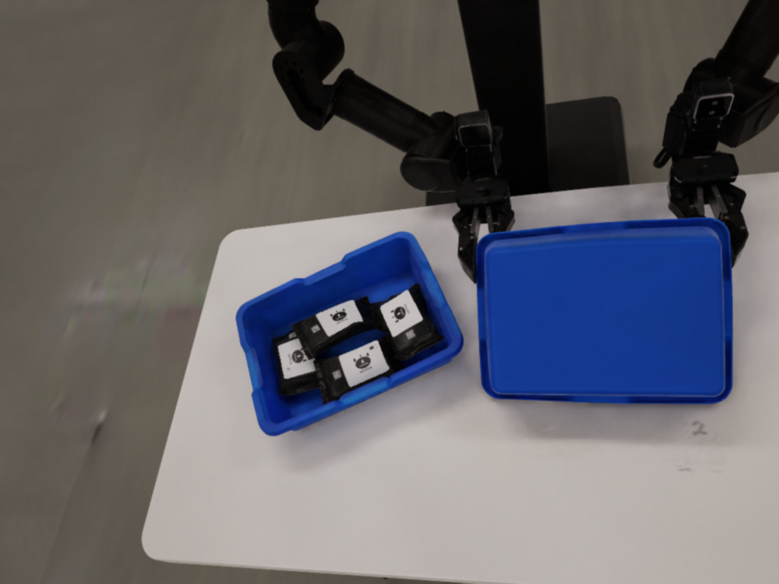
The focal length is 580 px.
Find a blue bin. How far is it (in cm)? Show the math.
Position in the image: (622, 347)
Edge pixels: (477, 310), (732, 310)
Size in the image = 732 - 477 = 255 px
True size ≈ 32.0 cm
Depth = focal length * true size / size in the image = 580 * 32.0 / 255 = 72.8 cm
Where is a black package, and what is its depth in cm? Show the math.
Position in the image: (348, 323)
Edge pixels: (300, 342), (373, 311)
Size in the image = sqrt((373 - 300)^2 + (342 - 311)^2) = 79 px
True size ≈ 12.9 cm
Depth = focal length * true size / size in the image = 580 * 12.9 / 79 = 94.7 cm
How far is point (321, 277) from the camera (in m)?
0.945
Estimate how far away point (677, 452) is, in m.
0.741
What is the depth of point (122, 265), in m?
2.282
